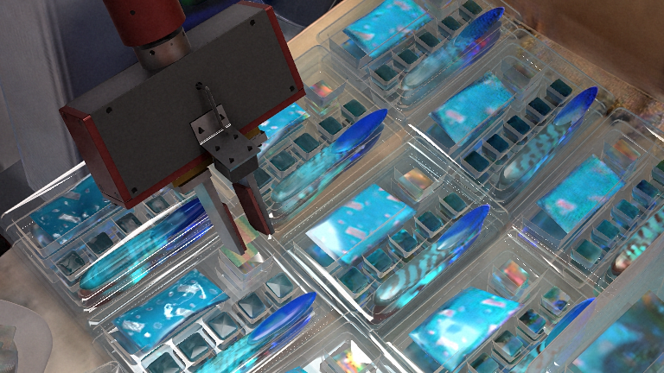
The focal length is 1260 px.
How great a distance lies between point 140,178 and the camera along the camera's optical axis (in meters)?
0.860

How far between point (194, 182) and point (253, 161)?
0.153 feet

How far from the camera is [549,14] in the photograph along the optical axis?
3.756ft

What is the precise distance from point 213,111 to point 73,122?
9.6cm

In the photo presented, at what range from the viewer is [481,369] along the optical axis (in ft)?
3.044

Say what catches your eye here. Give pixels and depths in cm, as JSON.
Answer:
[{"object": "blue packet", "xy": [63, 220], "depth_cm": 97.2}, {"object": "clear tray", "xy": [424, 181], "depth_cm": 103.1}]

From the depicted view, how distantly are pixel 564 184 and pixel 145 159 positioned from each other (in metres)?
0.349

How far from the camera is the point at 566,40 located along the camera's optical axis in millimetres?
1154

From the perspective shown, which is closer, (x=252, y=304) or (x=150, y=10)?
(x=150, y=10)

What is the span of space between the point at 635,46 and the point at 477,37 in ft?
0.457

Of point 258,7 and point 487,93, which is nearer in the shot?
point 258,7

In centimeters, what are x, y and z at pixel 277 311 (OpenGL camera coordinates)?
(-4.0, -9.2, -93.5)

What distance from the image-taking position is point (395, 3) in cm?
111.3

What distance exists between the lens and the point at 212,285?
95.0cm

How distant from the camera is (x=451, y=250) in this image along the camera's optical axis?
3.194 ft

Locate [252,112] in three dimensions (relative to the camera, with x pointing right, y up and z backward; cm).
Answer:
(-5.7, 5.3, -89.9)

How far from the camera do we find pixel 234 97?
88.9 cm
